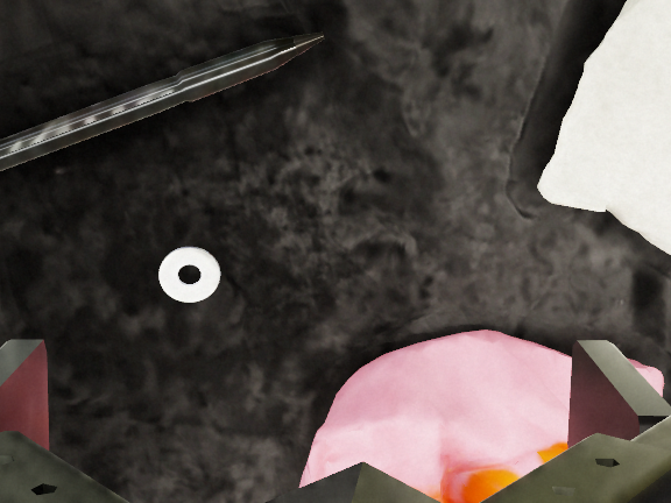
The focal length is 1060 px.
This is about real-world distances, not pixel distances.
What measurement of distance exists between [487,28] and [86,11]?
0.135m

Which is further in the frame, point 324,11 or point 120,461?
point 120,461

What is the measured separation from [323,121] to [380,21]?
0.039 metres

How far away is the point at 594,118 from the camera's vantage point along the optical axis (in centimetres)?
35.9

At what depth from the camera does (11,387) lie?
0.503 ft

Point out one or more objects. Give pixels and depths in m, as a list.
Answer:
- pen (39, 137): 0.354 m
- washer (203, 260): 0.383 m

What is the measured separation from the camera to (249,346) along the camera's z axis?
399 millimetres

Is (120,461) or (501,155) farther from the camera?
(120,461)

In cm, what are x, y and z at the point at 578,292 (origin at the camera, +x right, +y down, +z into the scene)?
(9.1, 1.5, 40.1)

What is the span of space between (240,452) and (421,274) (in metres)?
0.100

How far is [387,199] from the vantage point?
1.255 feet

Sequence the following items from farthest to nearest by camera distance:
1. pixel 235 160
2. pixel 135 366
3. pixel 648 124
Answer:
pixel 135 366, pixel 235 160, pixel 648 124

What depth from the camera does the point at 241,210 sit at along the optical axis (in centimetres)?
37.9

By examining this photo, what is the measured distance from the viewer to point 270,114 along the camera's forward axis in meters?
0.368

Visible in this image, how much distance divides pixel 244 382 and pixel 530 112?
146 millimetres

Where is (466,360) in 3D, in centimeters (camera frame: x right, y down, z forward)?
(4.8, 4.0, 38.9)

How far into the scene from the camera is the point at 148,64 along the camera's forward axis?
0.358 m

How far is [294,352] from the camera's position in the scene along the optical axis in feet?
1.317
